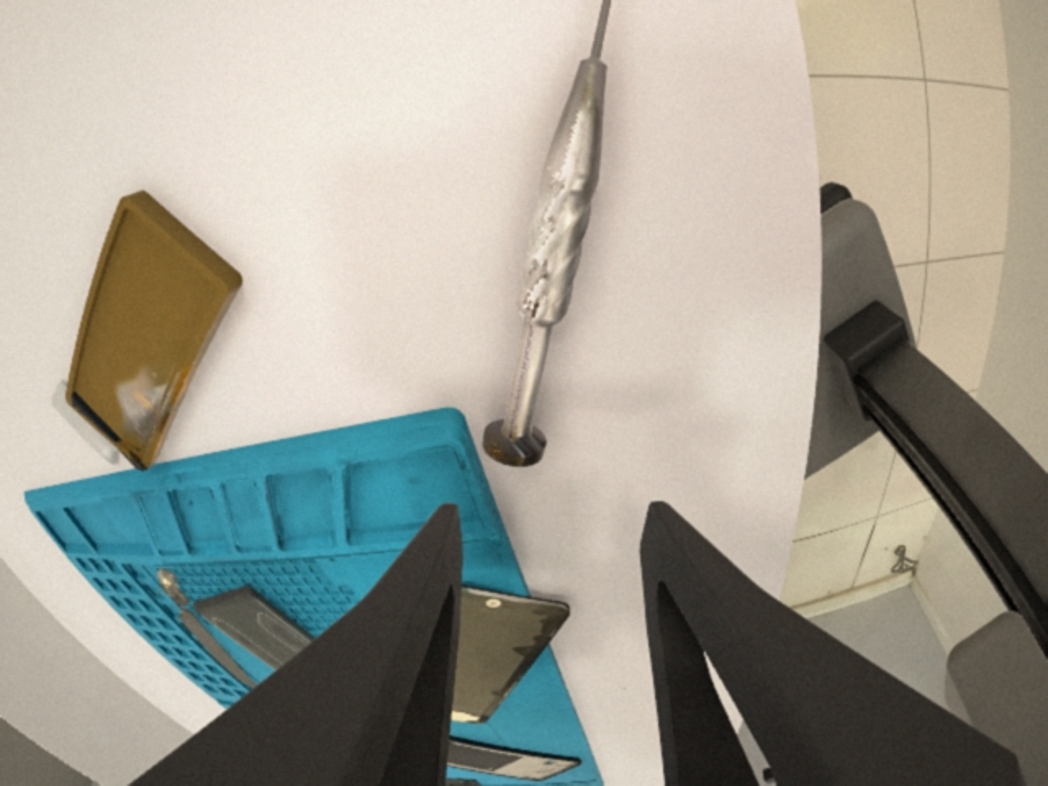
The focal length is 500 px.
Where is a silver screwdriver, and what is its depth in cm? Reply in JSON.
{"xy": [546, 300], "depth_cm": 12.2}
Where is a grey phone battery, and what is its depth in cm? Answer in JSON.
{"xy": [259, 621], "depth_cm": 22.0}
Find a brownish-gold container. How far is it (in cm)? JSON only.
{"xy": [138, 397], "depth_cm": 14.9}
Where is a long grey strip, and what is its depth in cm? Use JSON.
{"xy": [230, 662], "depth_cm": 25.9}
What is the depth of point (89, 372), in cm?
14.4
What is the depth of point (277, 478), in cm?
17.2
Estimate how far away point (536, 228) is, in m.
0.117
